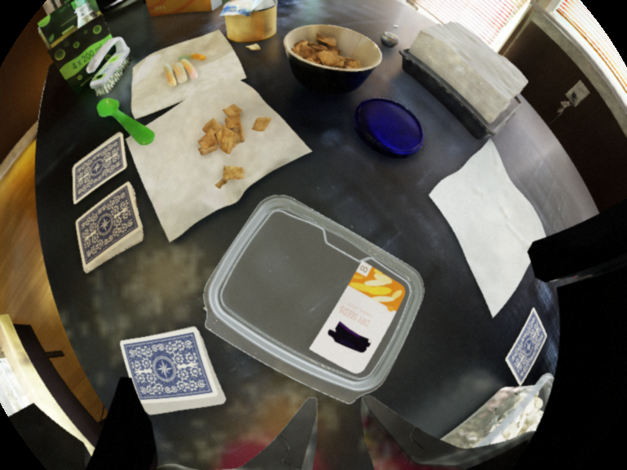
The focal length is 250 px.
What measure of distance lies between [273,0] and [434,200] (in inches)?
15.55

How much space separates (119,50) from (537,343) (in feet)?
2.580

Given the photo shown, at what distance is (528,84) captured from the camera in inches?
24.14

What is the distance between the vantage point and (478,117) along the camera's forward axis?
0.880 feet

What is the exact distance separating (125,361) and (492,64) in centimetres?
59.4

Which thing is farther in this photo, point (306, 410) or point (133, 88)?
point (133, 88)

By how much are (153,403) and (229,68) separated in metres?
0.402

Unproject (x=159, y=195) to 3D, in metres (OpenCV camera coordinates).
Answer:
(-0.151, -0.039, 0.206)

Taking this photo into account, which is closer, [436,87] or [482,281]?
[482,281]

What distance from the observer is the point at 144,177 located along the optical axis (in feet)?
0.688

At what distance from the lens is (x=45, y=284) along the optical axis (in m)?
0.737

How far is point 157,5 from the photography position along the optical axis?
0.302 m

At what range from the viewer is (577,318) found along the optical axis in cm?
0.9

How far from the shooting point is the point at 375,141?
0.245m

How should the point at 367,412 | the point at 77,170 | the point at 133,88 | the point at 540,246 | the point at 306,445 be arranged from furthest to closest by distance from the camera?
the point at 133,88 > the point at 77,170 > the point at 367,412 > the point at 306,445 > the point at 540,246

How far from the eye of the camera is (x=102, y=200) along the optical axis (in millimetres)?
197

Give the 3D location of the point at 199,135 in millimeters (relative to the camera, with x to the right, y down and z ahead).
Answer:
(-124, -108, 232)

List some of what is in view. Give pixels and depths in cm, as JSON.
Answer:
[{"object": "blue round lid", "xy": [401, 132], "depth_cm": 25.6}, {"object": "white napkin", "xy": [480, 236], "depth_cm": 23.9}, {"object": "clear lid", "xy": [313, 325], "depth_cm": 19.1}, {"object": "paper sheet", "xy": [152, 97], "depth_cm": 24.5}, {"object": "bowl", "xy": [353, 79], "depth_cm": 22.3}, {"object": "clear container", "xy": [471, 434], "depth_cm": 14.4}]
